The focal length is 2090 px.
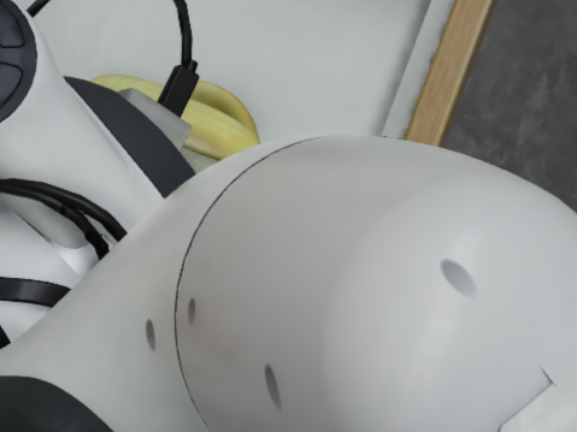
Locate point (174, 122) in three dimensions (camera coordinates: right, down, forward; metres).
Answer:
(-0.055, -0.045, 0.999)

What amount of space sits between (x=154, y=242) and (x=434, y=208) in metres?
0.13

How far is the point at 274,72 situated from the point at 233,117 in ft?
0.16

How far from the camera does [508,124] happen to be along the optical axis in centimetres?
194.6

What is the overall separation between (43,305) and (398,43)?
46.0cm

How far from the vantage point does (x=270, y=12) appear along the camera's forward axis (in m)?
1.23

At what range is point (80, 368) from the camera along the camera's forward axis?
659 millimetres

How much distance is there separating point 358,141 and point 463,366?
3.94 inches

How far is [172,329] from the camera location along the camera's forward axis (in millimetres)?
618

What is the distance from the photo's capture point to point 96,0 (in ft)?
4.05

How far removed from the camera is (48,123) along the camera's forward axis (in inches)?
32.11

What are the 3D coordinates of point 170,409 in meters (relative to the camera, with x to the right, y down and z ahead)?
(-0.036, 0.059, 0.638)

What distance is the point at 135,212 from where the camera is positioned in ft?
2.74

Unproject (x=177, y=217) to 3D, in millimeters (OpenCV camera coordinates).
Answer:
(-34, 0, 638)

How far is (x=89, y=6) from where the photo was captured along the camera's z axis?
1.23 metres

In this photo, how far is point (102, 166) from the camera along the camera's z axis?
0.83 metres

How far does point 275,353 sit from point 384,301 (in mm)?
42
